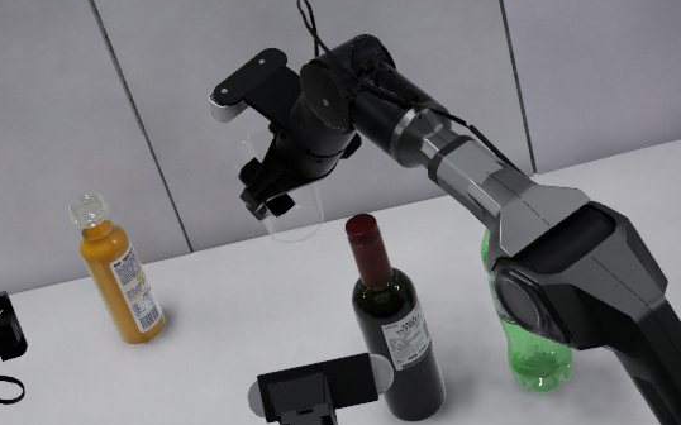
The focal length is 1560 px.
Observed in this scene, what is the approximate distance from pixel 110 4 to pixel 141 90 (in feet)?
0.360

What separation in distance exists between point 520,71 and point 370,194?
8.95 inches

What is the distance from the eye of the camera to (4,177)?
1720 mm

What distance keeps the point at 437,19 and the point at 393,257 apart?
27.0 cm

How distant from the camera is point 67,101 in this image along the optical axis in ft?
5.443

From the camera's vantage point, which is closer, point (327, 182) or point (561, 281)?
point (561, 281)

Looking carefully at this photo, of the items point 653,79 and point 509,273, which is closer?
point 509,273

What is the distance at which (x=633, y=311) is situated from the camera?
3.524ft

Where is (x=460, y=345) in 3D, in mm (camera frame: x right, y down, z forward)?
(121, 135, 1583)

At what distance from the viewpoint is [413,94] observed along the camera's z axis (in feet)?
3.942

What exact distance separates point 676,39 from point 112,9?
593mm

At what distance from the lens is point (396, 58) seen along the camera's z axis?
1.645m

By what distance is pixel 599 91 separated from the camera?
5.546 feet

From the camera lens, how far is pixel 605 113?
1.710 m

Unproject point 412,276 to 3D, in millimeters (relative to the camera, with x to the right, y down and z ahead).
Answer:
(77, 69, 1680)

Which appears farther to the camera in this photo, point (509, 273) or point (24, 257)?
point (24, 257)

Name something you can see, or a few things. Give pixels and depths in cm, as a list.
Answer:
- orange juice bottle (118, 277): 164.2 cm
- dark wine bottle (424, 394): 149.5 cm

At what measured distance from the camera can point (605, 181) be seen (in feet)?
5.639
